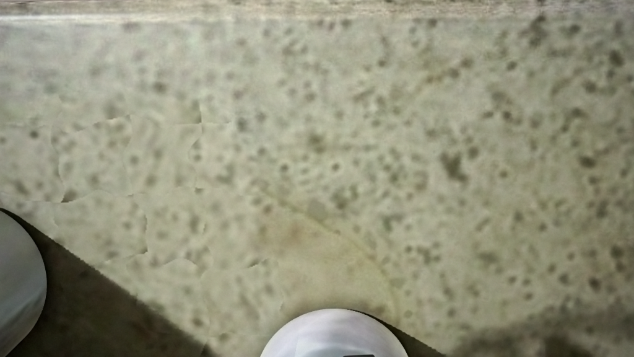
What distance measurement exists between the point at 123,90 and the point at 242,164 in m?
0.060

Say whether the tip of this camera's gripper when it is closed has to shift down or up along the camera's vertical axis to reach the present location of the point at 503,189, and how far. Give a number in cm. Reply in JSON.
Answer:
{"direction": "up", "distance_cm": 4.3}

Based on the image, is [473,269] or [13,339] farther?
[473,269]

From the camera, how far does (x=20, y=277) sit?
1.009 feet

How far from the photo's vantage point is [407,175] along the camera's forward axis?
1.083 feet

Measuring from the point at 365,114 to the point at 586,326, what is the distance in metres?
0.139

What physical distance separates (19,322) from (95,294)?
0.041 m

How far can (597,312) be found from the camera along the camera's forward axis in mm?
339

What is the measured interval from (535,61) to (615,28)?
3.6 cm

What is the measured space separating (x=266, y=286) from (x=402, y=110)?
0.326ft

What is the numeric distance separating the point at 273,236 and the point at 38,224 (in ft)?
0.346

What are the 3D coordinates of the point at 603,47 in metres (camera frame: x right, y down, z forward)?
(0.122, -0.056, 0.320)

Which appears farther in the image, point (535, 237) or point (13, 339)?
point (535, 237)

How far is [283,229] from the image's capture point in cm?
33.5

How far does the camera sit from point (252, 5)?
0.320m

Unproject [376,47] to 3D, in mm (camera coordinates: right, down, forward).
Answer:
(25, -56, 321)

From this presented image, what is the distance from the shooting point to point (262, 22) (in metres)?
0.320

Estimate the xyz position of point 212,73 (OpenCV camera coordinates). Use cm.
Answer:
(-4.5, -4.5, 32.4)

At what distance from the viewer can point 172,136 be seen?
1.079 feet

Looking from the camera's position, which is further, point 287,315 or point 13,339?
point 287,315

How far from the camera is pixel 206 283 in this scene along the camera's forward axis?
339 millimetres

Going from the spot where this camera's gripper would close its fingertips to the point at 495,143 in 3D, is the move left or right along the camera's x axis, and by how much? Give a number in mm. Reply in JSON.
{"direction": "right", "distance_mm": 49}

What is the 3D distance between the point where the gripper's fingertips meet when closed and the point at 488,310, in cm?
18.0

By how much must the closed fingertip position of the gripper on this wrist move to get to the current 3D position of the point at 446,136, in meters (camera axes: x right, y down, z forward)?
(0.028, -0.066, 0.161)

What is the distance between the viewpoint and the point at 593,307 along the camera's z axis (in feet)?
1.112
